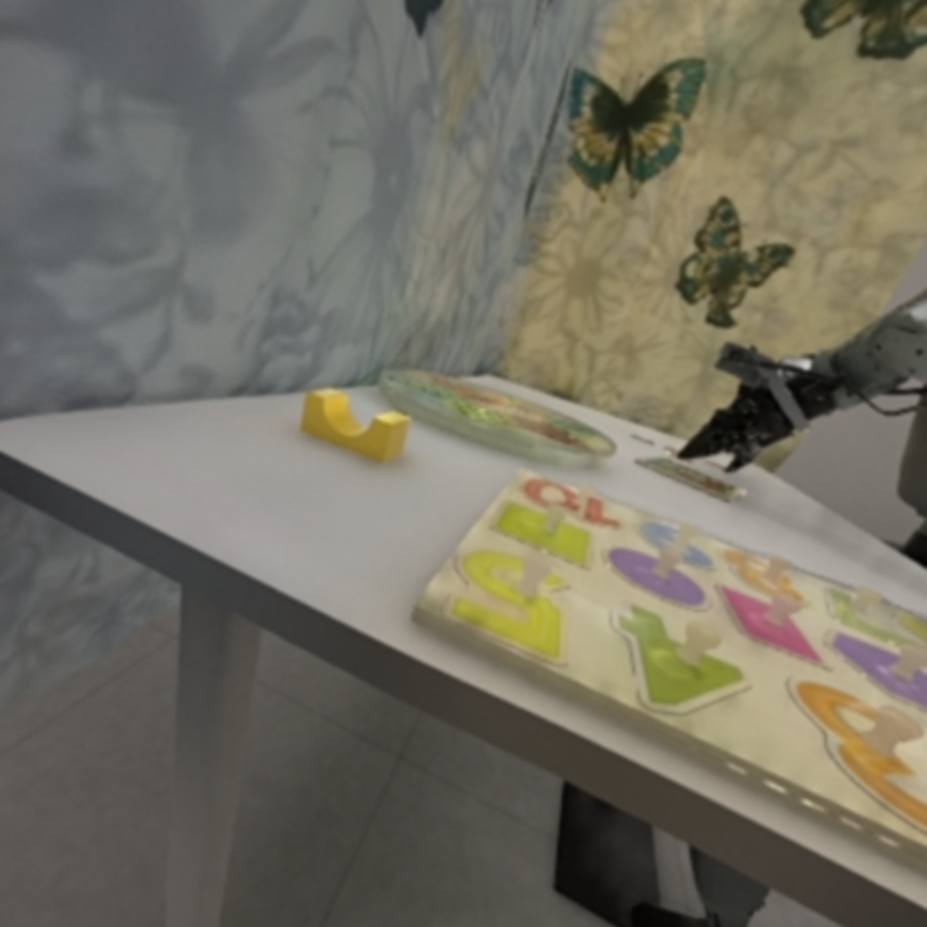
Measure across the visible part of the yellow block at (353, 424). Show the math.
Real span ≈ 6.6 cm
Opposite edges: (304, 406), (403, 443)
Span in the image = sqrt((403 - 304)^2 + (443 - 406)^2) = 106 px
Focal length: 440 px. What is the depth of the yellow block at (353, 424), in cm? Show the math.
Depth = focal length * real span / span in the image = 440 * 6.6 / 106 = 27.4 cm
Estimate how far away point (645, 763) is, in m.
0.118
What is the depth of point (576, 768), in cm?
12.5
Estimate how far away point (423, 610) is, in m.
0.140
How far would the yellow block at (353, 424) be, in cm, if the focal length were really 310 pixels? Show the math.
Depth = focal length * real span / span in the image = 310 * 6.6 / 106 = 19.3 cm
